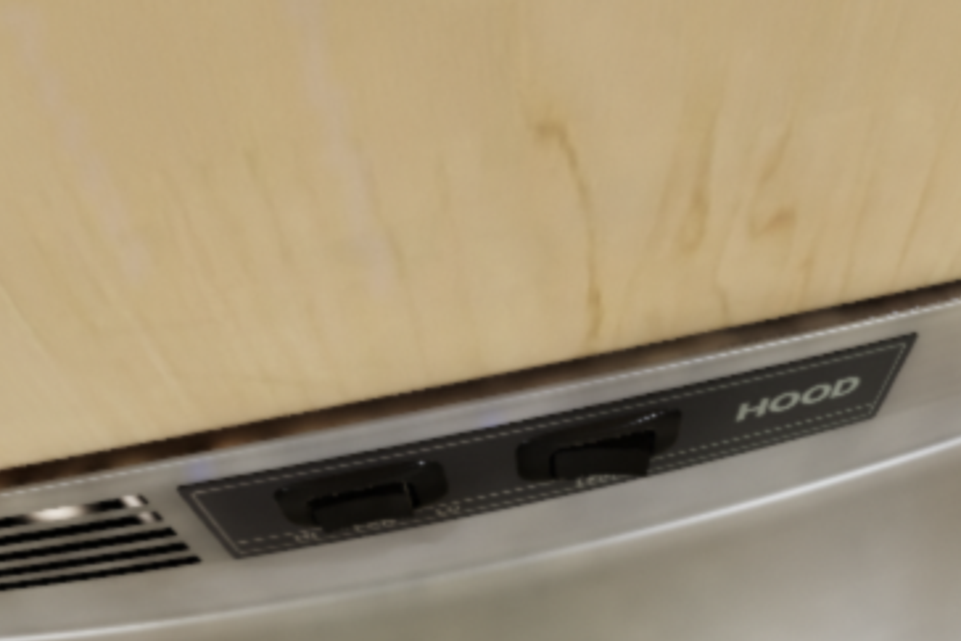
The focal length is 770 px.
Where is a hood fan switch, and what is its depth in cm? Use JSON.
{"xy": [397, 499], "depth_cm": 13.3}
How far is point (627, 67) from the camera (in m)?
0.089
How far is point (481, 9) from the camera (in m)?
0.078
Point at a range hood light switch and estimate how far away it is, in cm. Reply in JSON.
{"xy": [582, 460], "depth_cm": 14.1}
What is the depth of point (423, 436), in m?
0.129
